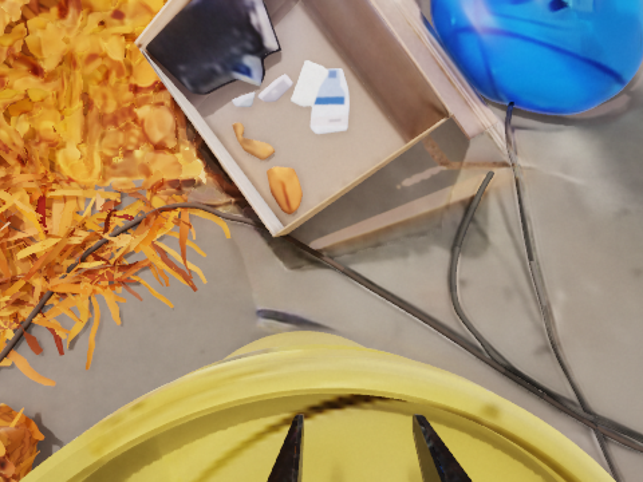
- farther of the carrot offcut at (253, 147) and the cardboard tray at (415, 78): the carrot offcut
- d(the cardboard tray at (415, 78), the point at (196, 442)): 331 millimeters
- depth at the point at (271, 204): 451 millimeters
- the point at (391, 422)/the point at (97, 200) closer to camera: the point at (391, 422)
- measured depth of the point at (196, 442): 162 millimeters
